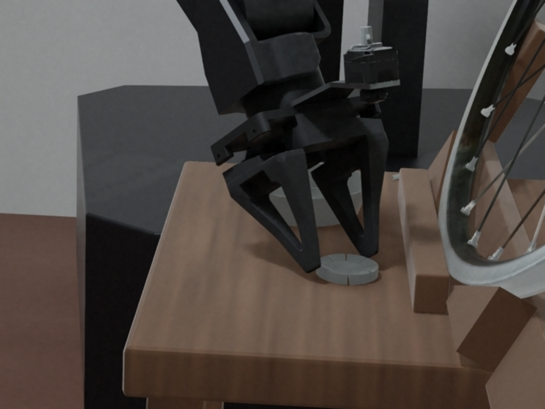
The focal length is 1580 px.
**Question:** From where the camera sits, does the spot at column 407, row 141 lie nearer than the round light grey disc at column 340, row 271?
**Answer:** no

**Question:** please estimate depth for the spot at column 298, row 227
**Answer:** ~102 centimeters

**Question:** Which is farther from the spot the photo was taken from, the spot at column 128, row 279 or the spot at column 512, row 93?
**Answer:** the spot at column 128, row 279

**Question:** How far do you reckon the spot at column 128, row 279 is from the round light grey disc at column 340, row 271?
**Answer:** ~52 centimeters

**Question:** What's the length of the vector from the spot at column 512, row 93 to the spot at column 469, row 160?
**Answer:** ~7 centimeters

